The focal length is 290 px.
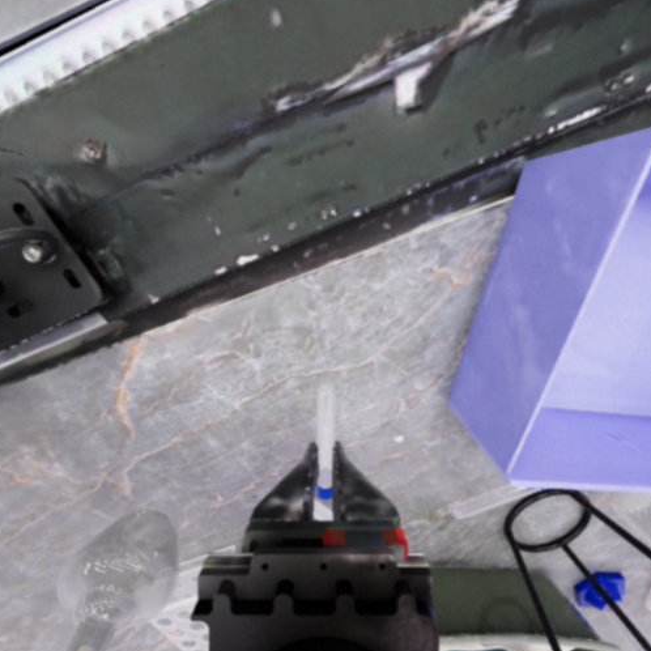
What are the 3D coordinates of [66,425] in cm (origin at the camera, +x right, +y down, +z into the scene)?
(-18.8, 7.2, 21.2)

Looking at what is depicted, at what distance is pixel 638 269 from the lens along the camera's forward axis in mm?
197

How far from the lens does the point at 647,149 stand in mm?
108

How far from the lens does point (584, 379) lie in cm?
22.5

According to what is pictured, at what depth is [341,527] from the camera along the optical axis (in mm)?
113

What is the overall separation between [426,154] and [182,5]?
13.9cm

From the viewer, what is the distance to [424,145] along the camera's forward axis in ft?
0.538

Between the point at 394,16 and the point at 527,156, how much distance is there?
0.353 ft

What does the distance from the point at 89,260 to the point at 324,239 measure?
0.429 ft

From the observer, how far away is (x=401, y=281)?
191 millimetres

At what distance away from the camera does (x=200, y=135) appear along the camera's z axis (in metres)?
0.154

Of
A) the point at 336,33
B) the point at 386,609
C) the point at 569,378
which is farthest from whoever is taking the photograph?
the point at 569,378

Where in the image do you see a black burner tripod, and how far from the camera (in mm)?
[547,624], 216 mm

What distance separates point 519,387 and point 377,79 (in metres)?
0.177

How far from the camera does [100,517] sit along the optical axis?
0.244 metres

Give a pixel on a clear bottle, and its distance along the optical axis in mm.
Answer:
[123, 581], 192 mm

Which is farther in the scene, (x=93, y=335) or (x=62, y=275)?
(x=93, y=335)

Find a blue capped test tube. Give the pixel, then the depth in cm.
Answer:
(322, 400), 16.9 cm

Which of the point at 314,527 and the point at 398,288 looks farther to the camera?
the point at 398,288

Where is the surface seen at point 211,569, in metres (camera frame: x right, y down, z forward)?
(-0.040, 0.085, 0.102)
